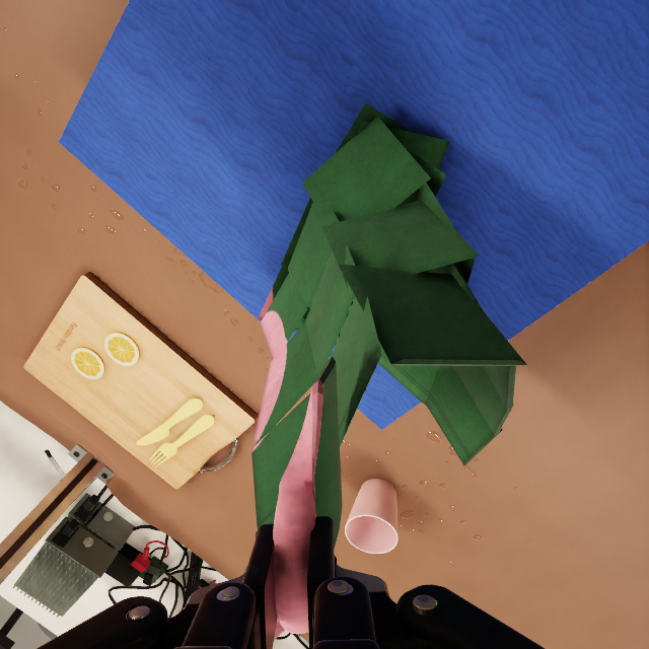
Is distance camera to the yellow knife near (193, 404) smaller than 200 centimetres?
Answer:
Yes.
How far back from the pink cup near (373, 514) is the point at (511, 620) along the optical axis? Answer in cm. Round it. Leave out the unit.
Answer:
15
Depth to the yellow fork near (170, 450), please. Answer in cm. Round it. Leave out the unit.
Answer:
82
